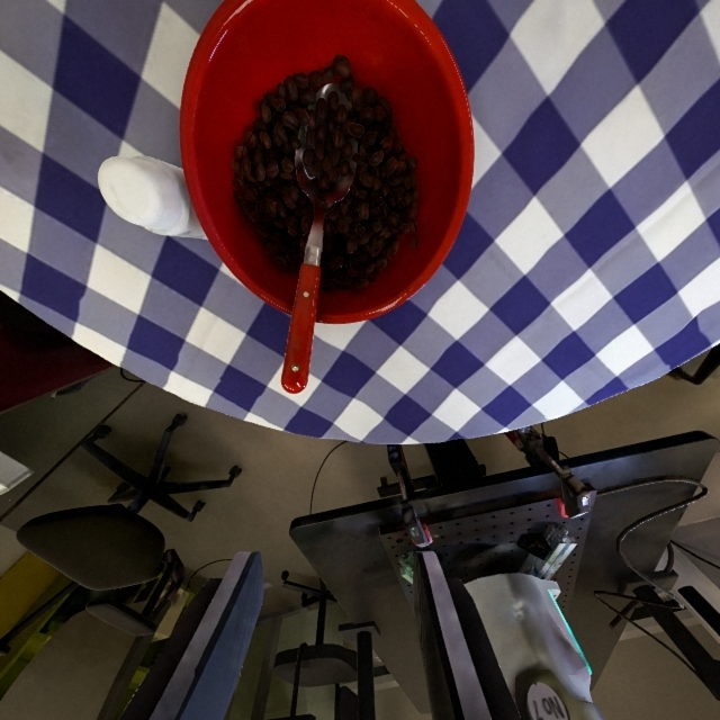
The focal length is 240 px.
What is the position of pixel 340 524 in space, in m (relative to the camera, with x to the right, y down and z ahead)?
(-0.029, 0.244, 0.355)

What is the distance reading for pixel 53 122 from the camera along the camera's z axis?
0.164m

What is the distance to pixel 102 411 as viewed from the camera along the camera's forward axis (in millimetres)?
1160

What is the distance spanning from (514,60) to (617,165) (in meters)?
0.110

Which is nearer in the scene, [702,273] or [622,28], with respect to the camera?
[622,28]

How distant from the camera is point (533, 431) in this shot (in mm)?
352

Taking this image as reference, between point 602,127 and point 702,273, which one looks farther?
point 702,273

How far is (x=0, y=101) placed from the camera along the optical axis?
15.9 cm

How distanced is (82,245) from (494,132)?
33.2cm

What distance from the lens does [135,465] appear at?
52.00 inches

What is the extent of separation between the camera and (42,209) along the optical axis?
185 millimetres

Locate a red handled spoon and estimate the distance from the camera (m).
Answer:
(296,370), 0.157 m

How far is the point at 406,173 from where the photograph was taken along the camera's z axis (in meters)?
0.168

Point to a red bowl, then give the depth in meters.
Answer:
(311,29), 0.124 meters

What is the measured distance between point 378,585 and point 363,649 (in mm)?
177

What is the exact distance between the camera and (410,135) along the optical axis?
0.159 meters

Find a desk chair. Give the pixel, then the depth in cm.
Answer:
[106,639], 88.6 cm

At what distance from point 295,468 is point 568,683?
1281mm

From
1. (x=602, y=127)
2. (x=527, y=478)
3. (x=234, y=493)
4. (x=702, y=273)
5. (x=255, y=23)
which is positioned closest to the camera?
(x=255, y=23)

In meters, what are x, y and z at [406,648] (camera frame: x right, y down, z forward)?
(0.113, 0.699, 0.582)
